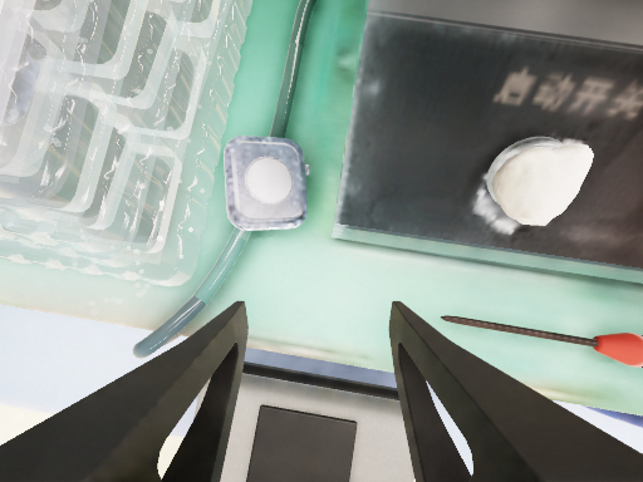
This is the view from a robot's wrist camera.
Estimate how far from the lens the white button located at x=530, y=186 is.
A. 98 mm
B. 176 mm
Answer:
A
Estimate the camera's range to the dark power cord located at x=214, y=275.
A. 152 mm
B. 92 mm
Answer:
A
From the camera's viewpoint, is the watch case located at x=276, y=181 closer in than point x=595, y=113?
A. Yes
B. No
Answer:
B
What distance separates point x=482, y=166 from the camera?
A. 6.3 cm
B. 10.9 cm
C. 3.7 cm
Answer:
B
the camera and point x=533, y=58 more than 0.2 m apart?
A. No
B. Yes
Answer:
A
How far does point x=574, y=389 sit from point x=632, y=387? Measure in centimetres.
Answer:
2.8 cm.
